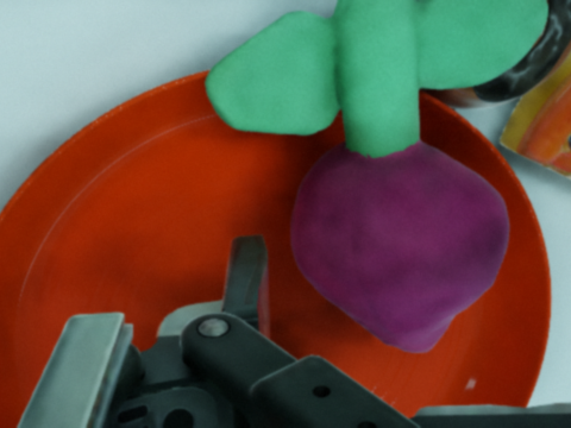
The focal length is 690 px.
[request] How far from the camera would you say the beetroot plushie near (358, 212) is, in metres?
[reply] 0.172 m
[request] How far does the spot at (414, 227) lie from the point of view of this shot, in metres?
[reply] 0.170 m
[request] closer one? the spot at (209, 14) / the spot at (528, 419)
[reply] the spot at (528, 419)
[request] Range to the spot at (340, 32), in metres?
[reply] 0.165 m
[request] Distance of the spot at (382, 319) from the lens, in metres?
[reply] 0.189 m
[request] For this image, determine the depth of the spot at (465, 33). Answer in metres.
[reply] 0.168 m
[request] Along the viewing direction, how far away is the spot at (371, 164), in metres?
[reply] 0.172 m
